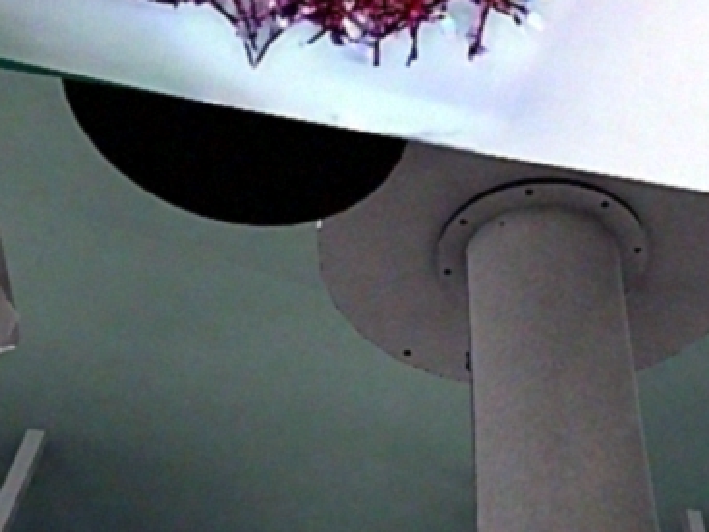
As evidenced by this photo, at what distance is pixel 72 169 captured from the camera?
4.561 ft

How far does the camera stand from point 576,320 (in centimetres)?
77.3

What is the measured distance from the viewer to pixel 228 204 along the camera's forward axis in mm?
760

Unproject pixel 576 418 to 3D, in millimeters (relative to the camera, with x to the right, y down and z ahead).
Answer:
(199, 135, 702)

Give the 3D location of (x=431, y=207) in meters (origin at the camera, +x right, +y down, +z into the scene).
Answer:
(0.091, -0.067, 0.908)

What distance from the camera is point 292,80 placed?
293mm

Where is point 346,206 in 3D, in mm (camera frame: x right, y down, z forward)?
(-5, -58, 758)

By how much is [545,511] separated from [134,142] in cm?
47.0

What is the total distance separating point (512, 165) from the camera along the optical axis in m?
0.848

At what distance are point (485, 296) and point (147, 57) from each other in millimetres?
601

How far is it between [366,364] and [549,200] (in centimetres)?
92.6

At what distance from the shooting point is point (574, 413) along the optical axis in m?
0.706

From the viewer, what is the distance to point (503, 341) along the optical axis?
2.578 ft

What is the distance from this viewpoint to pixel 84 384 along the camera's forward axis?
1.882 m

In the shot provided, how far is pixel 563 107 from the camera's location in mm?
288

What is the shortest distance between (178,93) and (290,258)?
3.937 feet

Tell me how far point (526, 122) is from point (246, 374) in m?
1.557
